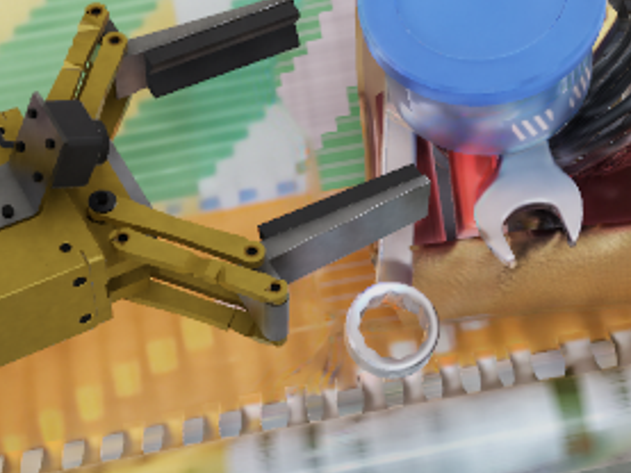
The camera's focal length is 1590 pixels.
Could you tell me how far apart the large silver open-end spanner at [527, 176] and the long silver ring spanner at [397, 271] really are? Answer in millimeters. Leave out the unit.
68
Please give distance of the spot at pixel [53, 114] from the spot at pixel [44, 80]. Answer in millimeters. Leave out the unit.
266
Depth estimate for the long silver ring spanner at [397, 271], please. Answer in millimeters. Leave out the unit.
638
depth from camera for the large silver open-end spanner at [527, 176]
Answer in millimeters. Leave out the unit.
651
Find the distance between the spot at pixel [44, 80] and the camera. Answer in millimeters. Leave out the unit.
828
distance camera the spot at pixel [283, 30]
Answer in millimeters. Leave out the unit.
670
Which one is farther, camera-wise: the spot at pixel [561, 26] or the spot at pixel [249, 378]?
spot at pixel [249, 378]
